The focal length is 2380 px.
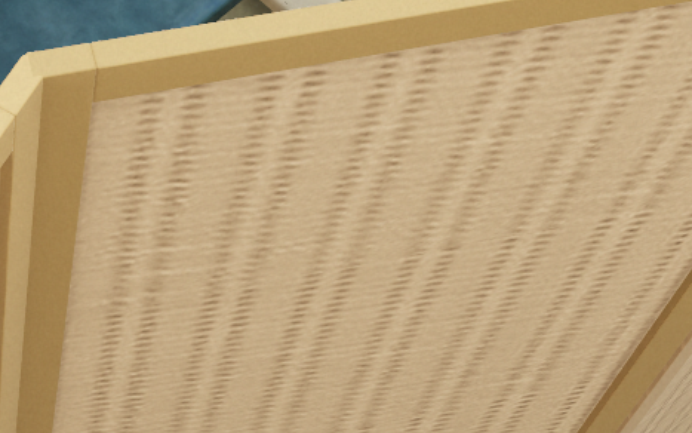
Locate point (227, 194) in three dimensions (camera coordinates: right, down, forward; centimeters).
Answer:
(-6.7, -1.2, 134.1)

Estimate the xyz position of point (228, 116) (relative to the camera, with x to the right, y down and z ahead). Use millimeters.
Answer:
(-61, -53, 1250)

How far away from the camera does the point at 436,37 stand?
121.7cm

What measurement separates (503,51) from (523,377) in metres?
0.563

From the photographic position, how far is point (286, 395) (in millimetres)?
1679

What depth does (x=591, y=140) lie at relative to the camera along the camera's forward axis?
141.3 cm

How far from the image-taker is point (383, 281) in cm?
152.9

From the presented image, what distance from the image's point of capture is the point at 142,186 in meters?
1.299

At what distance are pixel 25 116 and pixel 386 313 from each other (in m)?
0.486

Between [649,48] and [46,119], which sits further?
[649,48]

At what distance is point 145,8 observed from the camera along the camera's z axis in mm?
2265

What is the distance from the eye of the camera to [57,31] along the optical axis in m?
2.238

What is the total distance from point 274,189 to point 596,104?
0.191 meters

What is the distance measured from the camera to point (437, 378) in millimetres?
1738

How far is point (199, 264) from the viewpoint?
1.421 meters

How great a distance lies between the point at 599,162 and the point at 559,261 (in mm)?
152

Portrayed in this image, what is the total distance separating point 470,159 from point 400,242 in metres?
0.108

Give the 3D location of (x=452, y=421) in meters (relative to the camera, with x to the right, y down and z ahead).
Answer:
(0.082, 0.158, 1.843)

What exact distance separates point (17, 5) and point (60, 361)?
2.709 feet
